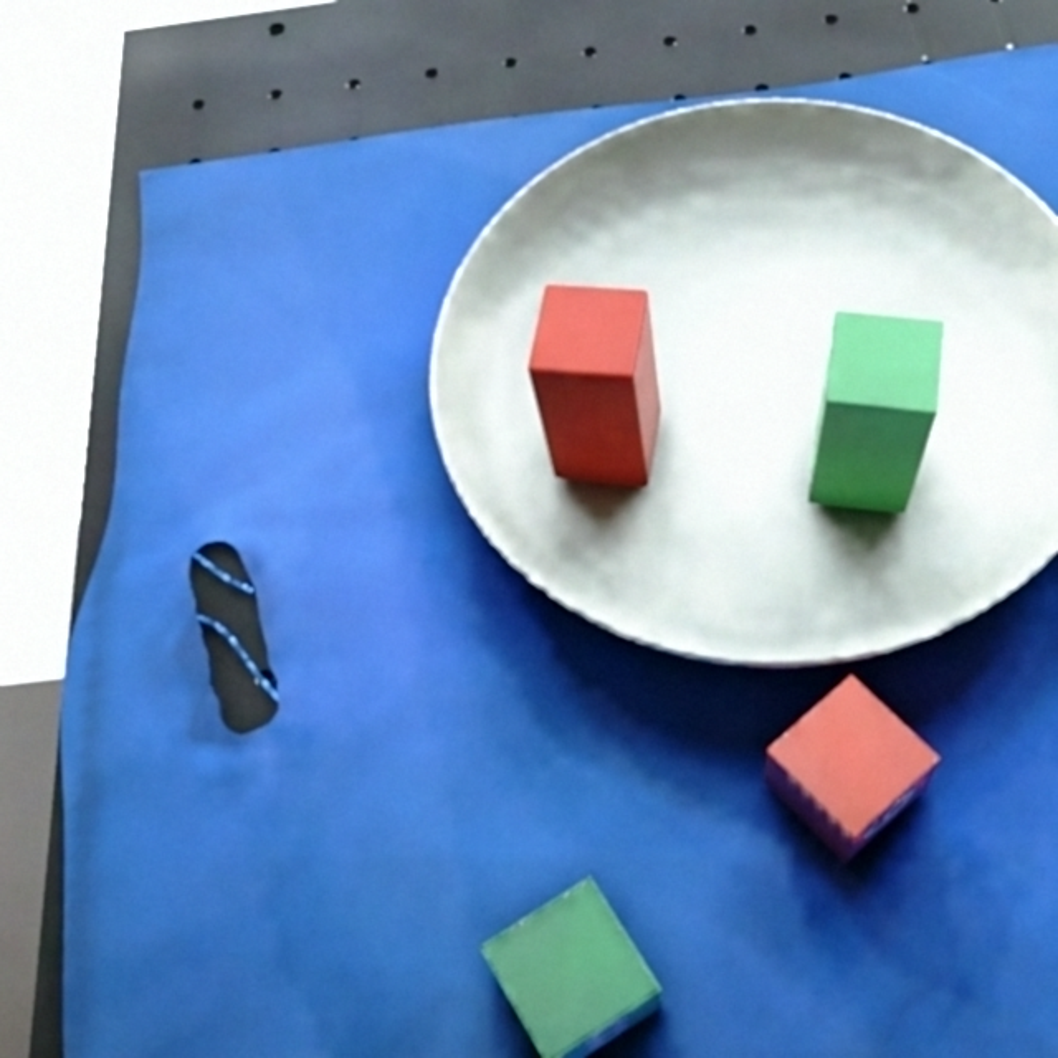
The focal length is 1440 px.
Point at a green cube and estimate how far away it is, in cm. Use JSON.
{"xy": [557, 984], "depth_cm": 34.3}
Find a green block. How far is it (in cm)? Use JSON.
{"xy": [863, 470], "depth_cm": 39.9}
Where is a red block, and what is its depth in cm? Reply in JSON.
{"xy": [620, 422], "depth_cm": 40.0}
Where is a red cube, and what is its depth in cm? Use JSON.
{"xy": [838, 800], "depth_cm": 35.6}
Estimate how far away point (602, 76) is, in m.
0.520
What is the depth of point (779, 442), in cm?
43.3
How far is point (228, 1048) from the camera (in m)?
0.370
